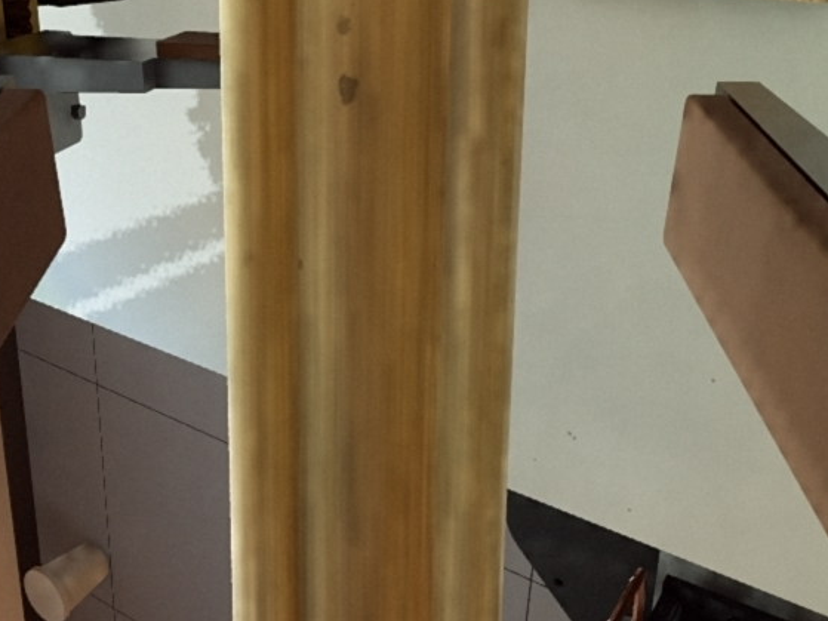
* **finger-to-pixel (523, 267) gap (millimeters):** 393
